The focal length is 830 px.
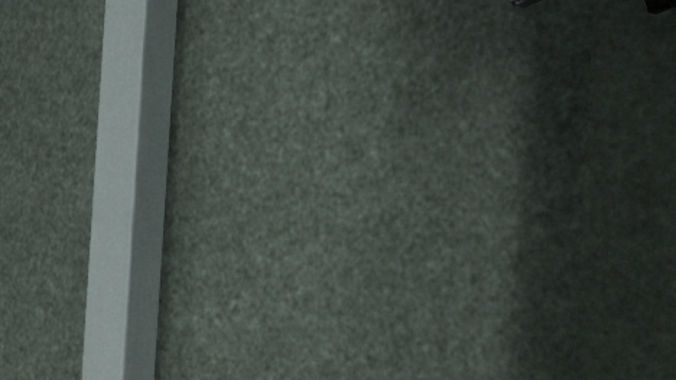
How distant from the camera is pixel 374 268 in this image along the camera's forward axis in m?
0.871

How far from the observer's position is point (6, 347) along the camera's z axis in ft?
3.554

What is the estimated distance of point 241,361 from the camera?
0.933 metres

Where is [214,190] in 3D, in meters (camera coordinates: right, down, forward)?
(-0.141, 0.000, 0.963)

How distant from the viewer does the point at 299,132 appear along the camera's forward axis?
920mm

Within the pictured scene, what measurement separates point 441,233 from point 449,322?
3.57 inches

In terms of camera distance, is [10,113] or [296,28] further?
[10,113]

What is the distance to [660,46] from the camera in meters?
0.762

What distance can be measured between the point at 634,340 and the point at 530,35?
12.16 inches

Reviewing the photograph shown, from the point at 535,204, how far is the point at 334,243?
220mm

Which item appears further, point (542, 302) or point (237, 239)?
point (237, 239)

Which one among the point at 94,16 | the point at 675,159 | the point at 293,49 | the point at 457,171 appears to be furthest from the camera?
the point at 94,16

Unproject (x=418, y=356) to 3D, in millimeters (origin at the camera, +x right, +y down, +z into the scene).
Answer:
(82, 170, 844)

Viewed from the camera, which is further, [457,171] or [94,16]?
[94,16]

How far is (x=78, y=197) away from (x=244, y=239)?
245mm

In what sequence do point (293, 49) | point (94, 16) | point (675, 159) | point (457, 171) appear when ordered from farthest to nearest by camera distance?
point (94, 16) → point (293, 49) → point (457, 171) → point (675, 159)

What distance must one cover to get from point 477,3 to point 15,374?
2.400ft

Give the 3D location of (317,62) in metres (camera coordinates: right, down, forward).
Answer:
(-0.022, -0.138, 0.917)

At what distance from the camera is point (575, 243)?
784 millimetres

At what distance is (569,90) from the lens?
2.611ft

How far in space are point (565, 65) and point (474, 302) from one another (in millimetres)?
248

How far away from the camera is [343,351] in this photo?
0.880 m

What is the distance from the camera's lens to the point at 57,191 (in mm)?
1063
